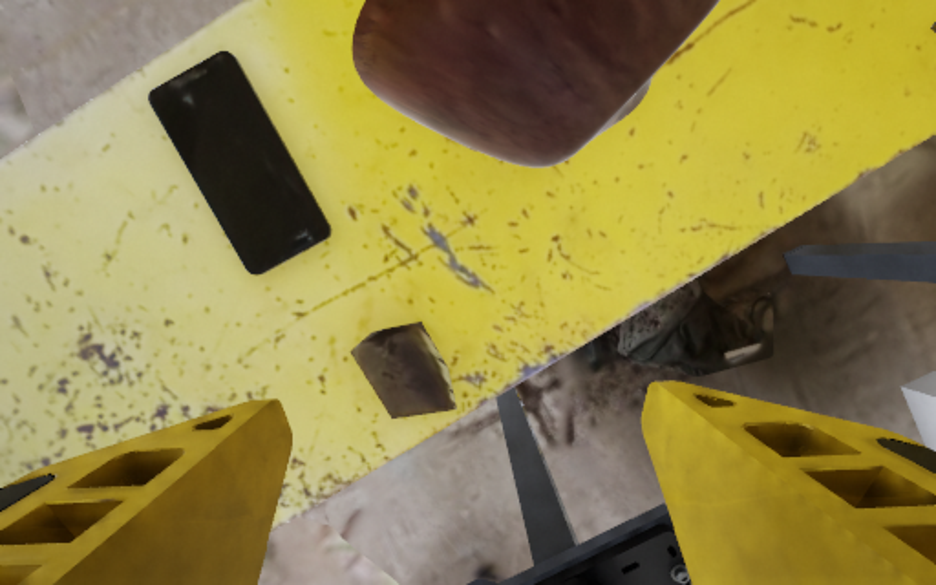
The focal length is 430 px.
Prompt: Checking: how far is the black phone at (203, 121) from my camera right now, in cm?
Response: 30.6 centimeters

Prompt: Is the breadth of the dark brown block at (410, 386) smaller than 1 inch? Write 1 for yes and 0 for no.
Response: 0

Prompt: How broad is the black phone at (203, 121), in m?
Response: 0.071 meters

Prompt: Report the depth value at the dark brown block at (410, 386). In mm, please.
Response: 303 millimeters

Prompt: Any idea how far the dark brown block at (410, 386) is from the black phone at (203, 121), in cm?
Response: 24.1 centimeters

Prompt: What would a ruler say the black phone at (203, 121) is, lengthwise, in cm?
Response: 15.1 centimeters

